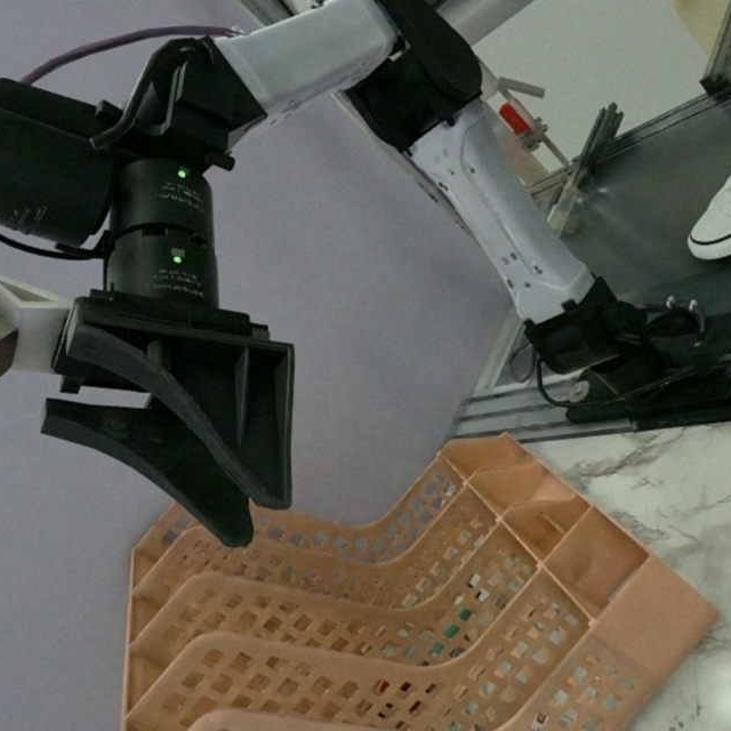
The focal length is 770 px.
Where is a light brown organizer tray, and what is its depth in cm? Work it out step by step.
Location: (210, 655)
Opposite edges: (130, 581), (685, 581)
Apparent size = 685 - 130 = 555 px
Real size ≈ 46.0 cm
Depth = focal length · real size / apparent size = 770 · 46.0 / 555 = 63.8 cm
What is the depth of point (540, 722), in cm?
60.1
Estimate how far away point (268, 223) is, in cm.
89.7
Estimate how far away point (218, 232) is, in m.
0.855
